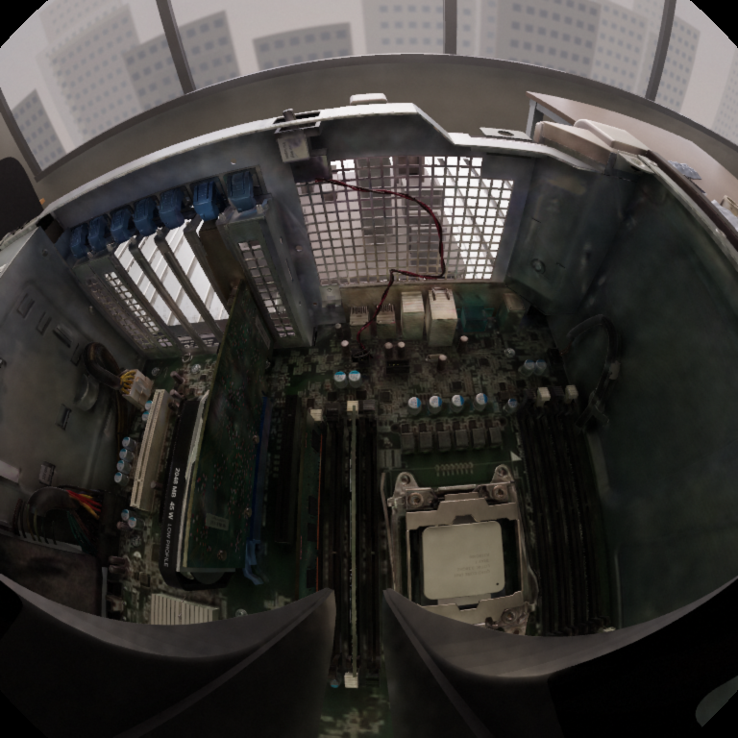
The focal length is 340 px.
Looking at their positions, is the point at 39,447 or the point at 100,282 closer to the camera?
the point at 39,447

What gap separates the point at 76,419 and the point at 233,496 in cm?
13.1

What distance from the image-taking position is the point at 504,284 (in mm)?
207

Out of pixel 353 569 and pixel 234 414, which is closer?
pixel 353 569

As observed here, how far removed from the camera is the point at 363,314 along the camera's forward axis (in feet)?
0.733

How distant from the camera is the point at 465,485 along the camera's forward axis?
0.170 m

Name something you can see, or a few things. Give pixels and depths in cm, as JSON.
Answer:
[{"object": "graphics card", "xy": [216, 502], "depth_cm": 13.1}, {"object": "green ram stick", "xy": [353, 526], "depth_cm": 14.0}]

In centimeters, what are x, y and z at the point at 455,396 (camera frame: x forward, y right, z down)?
(19.6, 5.1, 1.6)

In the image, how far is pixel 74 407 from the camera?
0.162 metres

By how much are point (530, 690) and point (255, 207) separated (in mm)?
181

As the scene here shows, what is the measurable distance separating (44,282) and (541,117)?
1.730m

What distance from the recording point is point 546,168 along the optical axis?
0.129m

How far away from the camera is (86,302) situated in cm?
17.2

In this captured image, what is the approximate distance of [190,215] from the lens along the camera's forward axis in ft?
0.504

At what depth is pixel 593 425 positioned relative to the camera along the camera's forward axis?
17.7 centimetres

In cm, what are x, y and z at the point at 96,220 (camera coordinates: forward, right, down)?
(14.2, -16.4, -8.9)

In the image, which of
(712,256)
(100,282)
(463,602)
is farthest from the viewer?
(100,282)

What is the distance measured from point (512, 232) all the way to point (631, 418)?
0.407 feet
